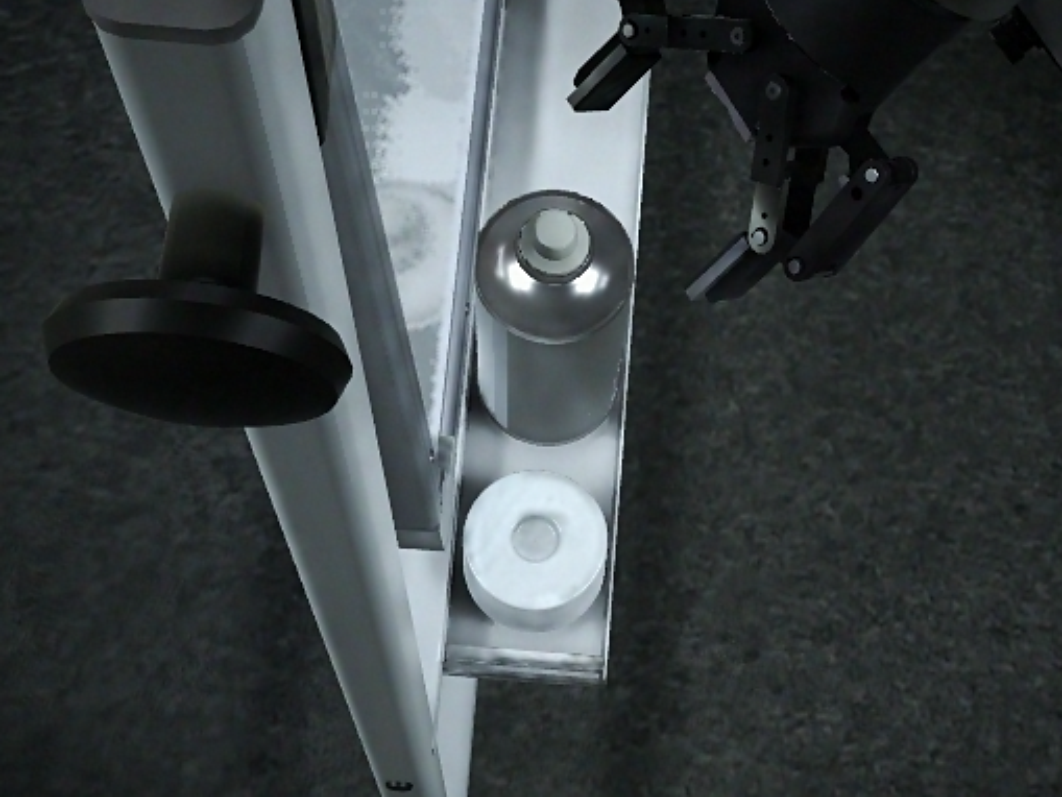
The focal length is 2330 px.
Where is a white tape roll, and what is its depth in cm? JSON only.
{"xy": [524, 520], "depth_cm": 101.7}
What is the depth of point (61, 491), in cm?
172.9
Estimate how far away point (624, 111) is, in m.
1.130
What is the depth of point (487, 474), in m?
1.067
